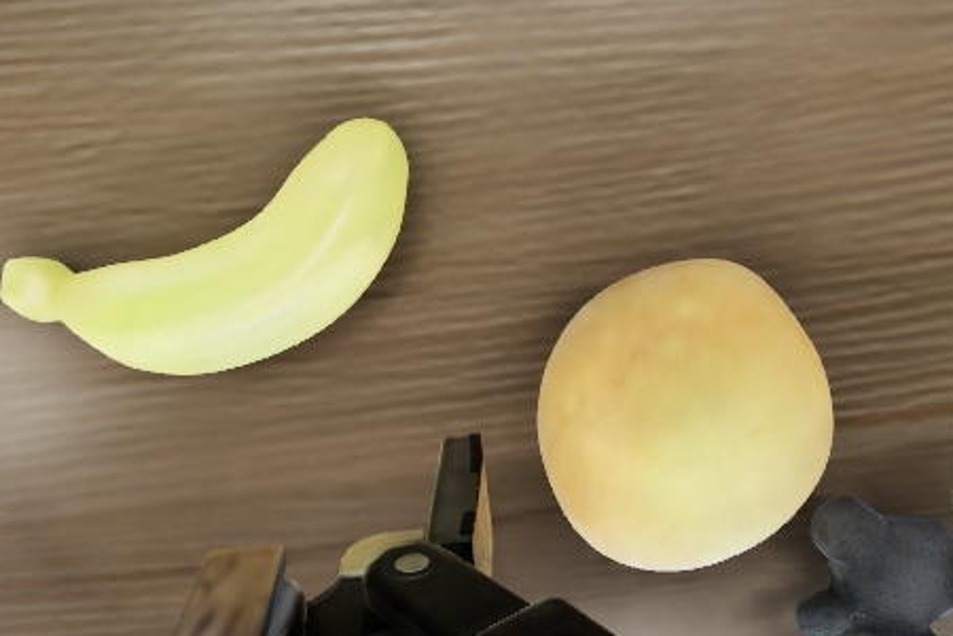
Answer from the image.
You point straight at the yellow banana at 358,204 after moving 3 in left and 1 in up.
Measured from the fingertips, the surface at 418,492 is 4 in away.
